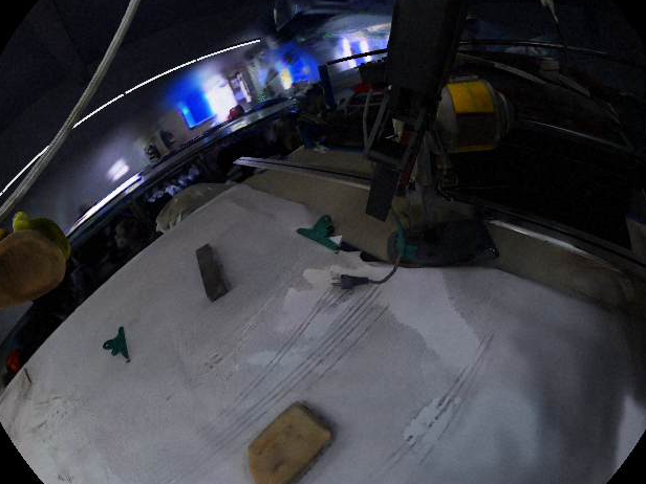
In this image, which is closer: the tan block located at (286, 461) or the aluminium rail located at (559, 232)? tan block
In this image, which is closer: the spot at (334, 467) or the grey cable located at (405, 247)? spot at (334, 467)
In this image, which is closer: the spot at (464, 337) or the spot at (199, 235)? spot at (464, 337)
